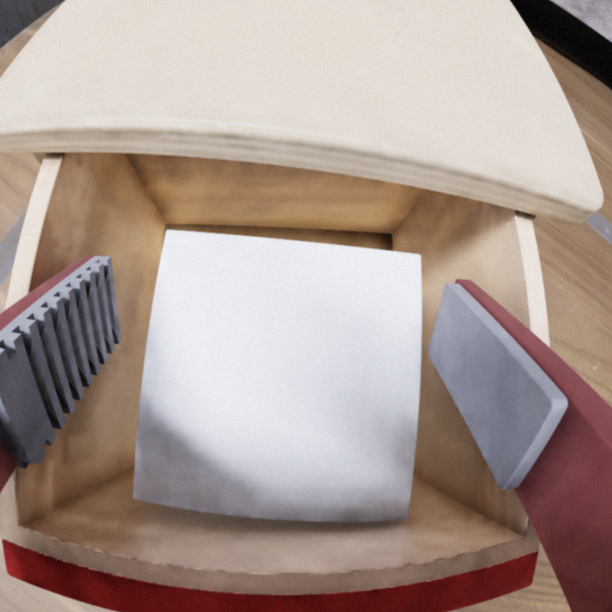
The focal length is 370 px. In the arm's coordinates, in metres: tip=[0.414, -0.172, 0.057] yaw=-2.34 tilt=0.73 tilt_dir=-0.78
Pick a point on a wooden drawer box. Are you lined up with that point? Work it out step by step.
Wooden drawer box: pixel (349, 27)
Going straight down, the gripper lands at: (276, 319)
Error right in the picture ≈ 0.012 m
Error up in the picture ≈ 0.061 m
Picture right, in the arm's axes = (cos(yaw), sin(yaw)) = (cos(-2.34), sin(-2.34)) = (-0.696, -0.718)
Picture up, in the arm's axes = (-sin(yaw), cos(yaw)) = (0.718, -0.696)
Move = error right × picture right + error up × picture up = 0.012 × (-0.696, -0.718) + 0.061 × (0.718, -0.696) = (0.035, -0.051) m
Target = tip + move = (0.414, -0.172) + (0.035, -0.051) = (0.449, -0.223) m
Length of the move = √(0.035² + (-0.051)²) = 0.062 m
Lined up (within 0.02 m)? 0.062 ≥ 0.02, so no
